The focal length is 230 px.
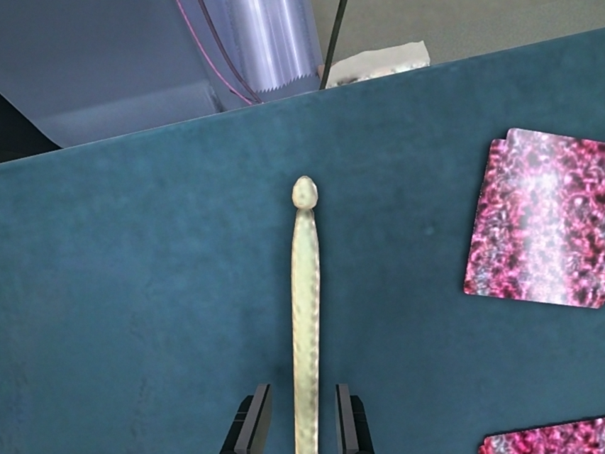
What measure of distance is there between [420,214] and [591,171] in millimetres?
100

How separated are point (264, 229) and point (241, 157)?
0.147ft

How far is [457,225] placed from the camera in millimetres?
130

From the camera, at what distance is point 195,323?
0.151m

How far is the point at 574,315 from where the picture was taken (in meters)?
0.128

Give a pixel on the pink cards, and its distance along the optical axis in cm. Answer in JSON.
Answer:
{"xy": [537, 197], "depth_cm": 12.1}

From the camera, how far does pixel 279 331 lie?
146 millimetres

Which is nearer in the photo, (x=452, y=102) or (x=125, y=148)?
(x=452, y=102)

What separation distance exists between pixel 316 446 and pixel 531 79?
9.81 inches

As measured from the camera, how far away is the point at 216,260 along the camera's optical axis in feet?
0.478

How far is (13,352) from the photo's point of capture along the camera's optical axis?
0.163 meters

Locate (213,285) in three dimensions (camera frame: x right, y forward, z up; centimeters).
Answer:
(-5.4, 14.7, -3.6)

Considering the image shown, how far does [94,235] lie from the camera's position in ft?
0.496

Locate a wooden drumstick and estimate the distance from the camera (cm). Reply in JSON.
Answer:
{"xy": [307, 391], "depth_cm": 13.0}

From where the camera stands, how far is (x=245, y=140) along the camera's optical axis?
0.138 meters

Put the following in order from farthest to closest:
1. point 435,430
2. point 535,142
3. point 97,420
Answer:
point 97,420, point 435,430, point 535,142

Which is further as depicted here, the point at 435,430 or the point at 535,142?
the point at 435,430

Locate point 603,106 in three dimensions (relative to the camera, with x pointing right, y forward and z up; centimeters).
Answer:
(17.4, 11.7, 6.9)

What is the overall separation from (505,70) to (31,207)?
0.290 m
